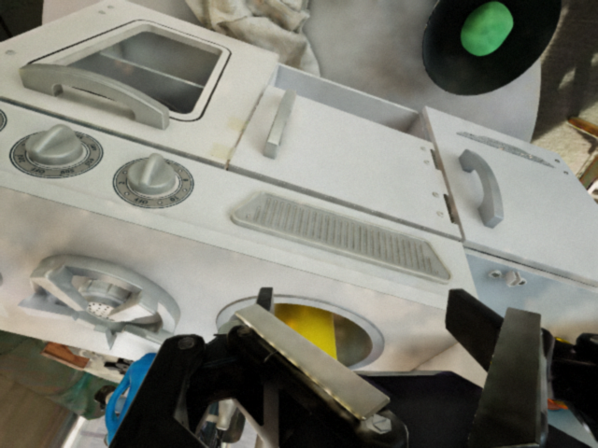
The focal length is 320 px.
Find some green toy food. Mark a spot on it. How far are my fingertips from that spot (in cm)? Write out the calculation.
Where the fingertips would meet: at (356, 295), depth ≈ 16.9 cm
Green toy food: at (486, 35), depth ≈ 44.1 cm
Forward = object depth - fingertip depth = 44.1 - 16.9 = 27.2 cm
Right of the fingertips ≈ 22.9 cm
Down from the fingertips ≈ -29.9 cm
Total distance = √(forward² + right² + down²) = √(27.2² + 22.9² + (-29.9)²) = 46.5 cm
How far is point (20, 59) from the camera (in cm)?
30.7
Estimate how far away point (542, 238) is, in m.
0.35
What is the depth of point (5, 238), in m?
0.25
